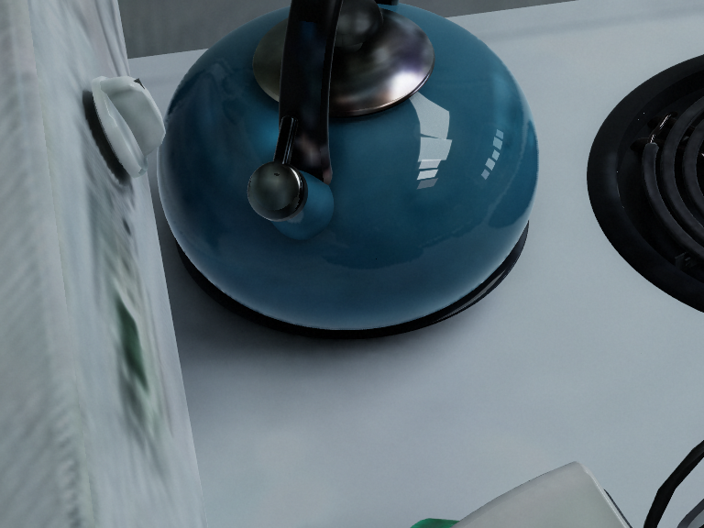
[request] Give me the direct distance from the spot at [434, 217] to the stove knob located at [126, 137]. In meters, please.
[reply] It comes to 0.2 m.
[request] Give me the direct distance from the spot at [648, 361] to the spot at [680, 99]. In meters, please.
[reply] It comes to 0.2 m.
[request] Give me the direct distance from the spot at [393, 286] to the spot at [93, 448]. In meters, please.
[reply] It comes to 0.4 m.
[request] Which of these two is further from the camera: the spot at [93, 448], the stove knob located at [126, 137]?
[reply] The stove knob located at [126, 137] is further.
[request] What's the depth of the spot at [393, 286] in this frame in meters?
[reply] The camera is 1.3 m from the spot at [393, 286].
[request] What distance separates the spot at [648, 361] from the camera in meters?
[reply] Roughly 1.3 m.
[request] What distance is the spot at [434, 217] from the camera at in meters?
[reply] 1.3 m, roughly.
